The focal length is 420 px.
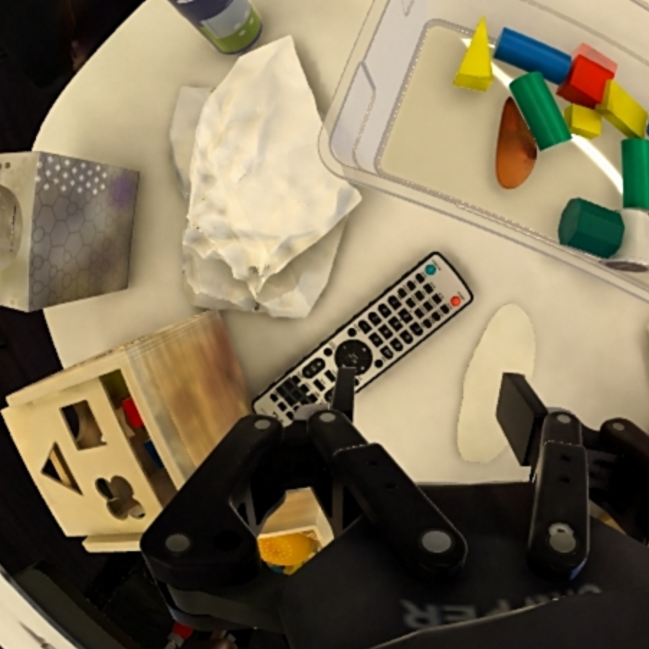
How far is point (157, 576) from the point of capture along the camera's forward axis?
0.069 meters

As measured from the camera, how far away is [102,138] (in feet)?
1.137

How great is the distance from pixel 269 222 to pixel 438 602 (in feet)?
0.846

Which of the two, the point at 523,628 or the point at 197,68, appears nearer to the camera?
the point at 523,628

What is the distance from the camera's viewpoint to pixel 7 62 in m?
1.114

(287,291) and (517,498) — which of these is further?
(287,291)

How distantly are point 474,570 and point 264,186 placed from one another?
262 mm

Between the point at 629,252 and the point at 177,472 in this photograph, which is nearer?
the point at 177,472

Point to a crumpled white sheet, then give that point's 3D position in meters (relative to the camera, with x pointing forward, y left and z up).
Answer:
[230,153], at (0.265, 0.066, 0.116)

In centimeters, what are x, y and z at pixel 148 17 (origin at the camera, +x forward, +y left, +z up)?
(31.5, 18.6, 30.3)

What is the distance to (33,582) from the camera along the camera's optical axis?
297 millimetres

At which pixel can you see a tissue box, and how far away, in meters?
[84, 246], 0.295 meters

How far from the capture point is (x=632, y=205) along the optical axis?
10.39 inches

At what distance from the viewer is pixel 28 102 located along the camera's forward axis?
1.132 metres

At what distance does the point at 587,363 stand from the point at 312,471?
0.314m

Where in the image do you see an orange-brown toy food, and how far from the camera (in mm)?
(510, 167), 287 mm

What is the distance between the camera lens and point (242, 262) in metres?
0.312

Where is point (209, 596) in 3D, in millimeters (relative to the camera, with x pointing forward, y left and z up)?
(68, 24, -53)

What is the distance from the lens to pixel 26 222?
23.2 centimetres
